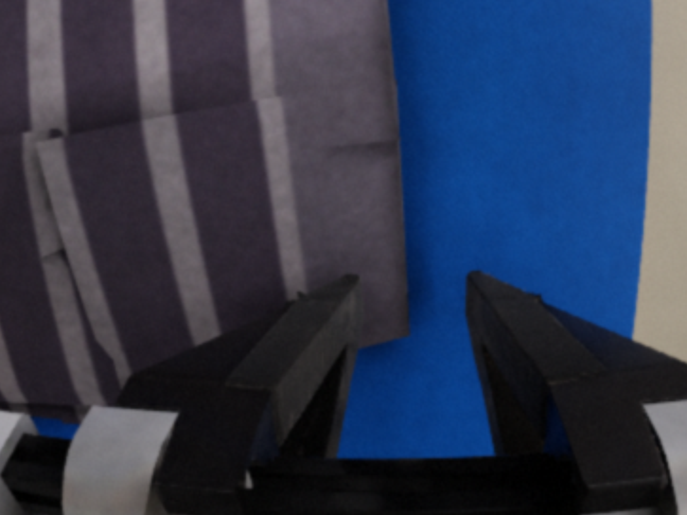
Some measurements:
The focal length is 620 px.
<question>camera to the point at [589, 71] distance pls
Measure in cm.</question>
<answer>15</answer>
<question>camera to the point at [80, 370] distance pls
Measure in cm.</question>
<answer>15</answer>
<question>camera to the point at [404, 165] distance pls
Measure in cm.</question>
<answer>16</answer>
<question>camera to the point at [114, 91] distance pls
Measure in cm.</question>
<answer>13</answer>
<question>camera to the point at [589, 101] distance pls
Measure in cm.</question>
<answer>16</answer>
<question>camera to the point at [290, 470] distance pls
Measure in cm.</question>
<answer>9</answer>
